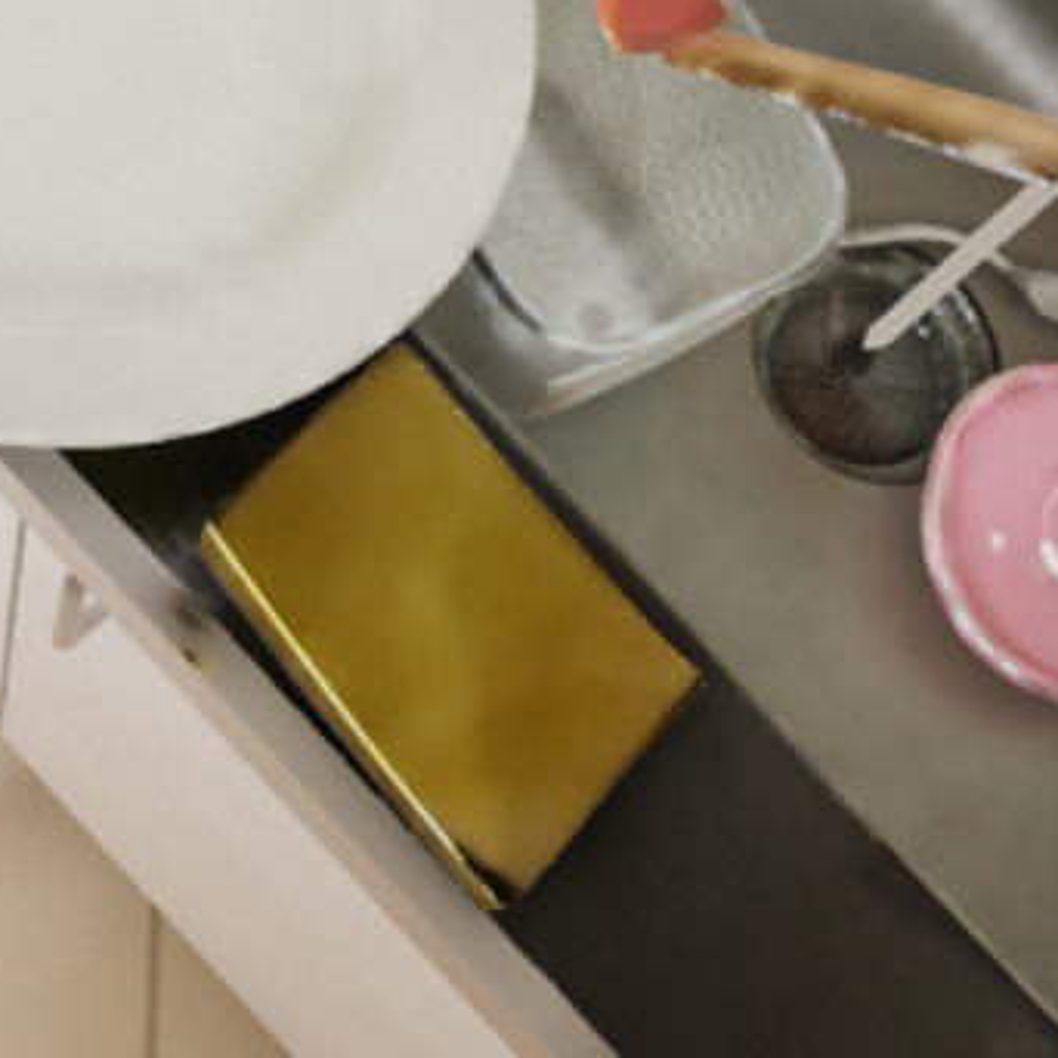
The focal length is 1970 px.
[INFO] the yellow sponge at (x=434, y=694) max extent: 4.6 in
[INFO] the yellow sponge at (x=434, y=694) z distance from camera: 18.9 in
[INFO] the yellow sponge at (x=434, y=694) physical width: 3.0 in
